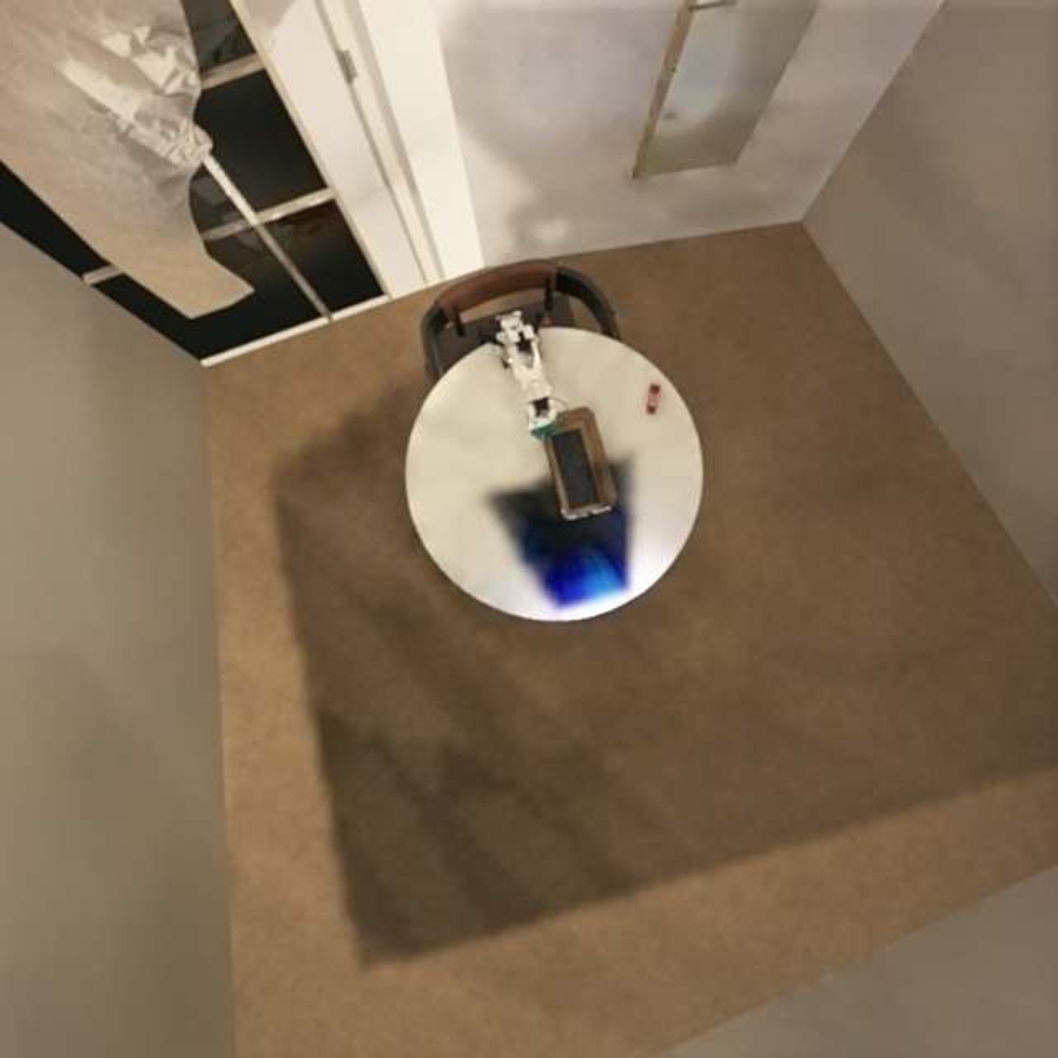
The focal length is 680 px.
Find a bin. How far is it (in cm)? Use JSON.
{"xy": [577, 475], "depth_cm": 168.8}
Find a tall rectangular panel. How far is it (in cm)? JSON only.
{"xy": [738, 52], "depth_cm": 163.2}
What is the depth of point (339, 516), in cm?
244.9
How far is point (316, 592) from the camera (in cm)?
242.2
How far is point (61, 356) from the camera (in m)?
1.748
